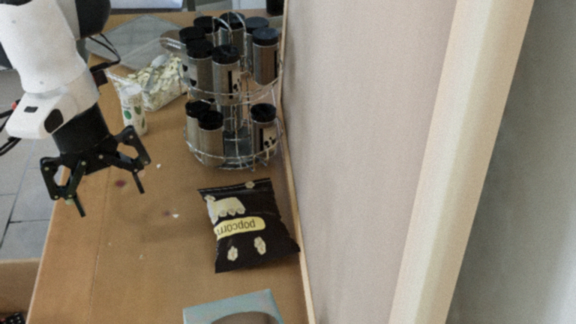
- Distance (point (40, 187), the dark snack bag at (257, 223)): 1.773 meters
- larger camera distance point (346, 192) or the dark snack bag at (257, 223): The dark snack bag at (257, 223)
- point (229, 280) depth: 1.091 meters
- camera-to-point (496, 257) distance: 0.610 meters
